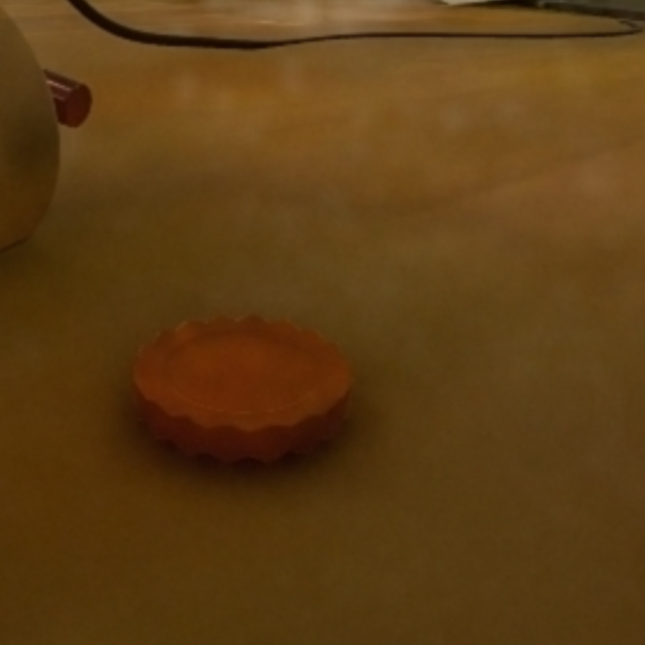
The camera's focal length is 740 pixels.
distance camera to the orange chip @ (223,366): 4.3 inches
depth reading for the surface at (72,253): 6.2 inches
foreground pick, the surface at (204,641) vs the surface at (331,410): the surface at (204,641)
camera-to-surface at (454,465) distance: 4.0 inches
